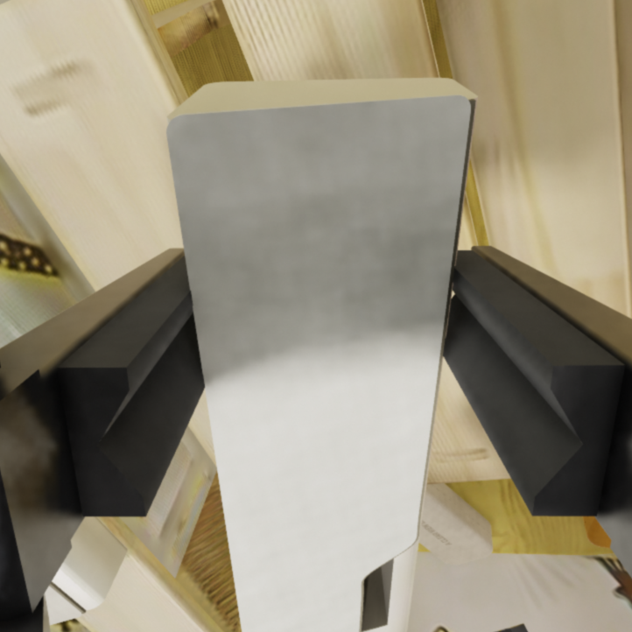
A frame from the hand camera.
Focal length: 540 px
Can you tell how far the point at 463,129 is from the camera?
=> About 3.4 inches
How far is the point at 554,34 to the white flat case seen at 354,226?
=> About 8.0 inches
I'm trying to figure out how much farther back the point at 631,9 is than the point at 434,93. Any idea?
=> About 7.1 inches
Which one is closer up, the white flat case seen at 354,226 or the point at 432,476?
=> The white flat case seen at 354,226
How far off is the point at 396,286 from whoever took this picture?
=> About 3.8 inches
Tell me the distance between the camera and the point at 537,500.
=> About 2.5 inches
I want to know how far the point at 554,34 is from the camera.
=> About 9.2 inches
